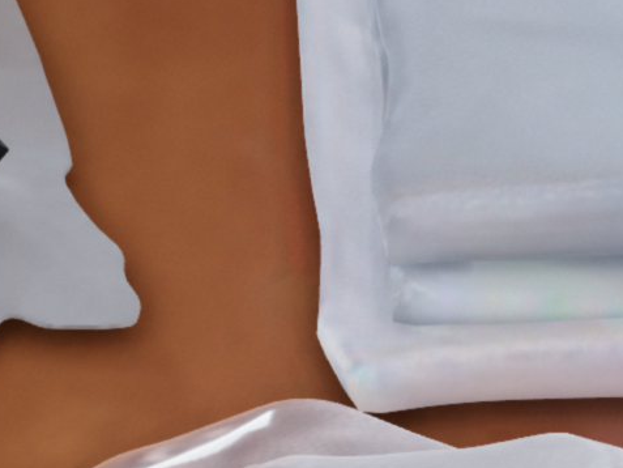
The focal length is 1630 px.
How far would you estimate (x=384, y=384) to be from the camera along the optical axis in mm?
387

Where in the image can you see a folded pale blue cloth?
(598, 296)

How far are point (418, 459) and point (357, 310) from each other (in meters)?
0.131

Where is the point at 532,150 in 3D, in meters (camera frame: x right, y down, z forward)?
(0.055, -0.021, 0.409)

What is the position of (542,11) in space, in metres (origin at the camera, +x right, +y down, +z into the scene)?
(0.064, -0.062, 0.459)

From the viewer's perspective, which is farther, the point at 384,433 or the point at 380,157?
the point at 380,157

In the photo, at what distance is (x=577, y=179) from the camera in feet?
1.310

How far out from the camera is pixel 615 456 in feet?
0.892

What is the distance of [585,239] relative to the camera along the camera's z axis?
0.402 m

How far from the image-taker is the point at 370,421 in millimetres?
351

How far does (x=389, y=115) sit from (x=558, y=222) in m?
0.055

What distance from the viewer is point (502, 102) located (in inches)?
16.76

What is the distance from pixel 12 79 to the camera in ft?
1.579

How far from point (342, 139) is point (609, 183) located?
0.089 meters

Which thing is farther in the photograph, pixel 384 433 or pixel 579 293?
pixel 579 293

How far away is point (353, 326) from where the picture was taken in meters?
0.401

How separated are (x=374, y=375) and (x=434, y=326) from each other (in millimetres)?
22
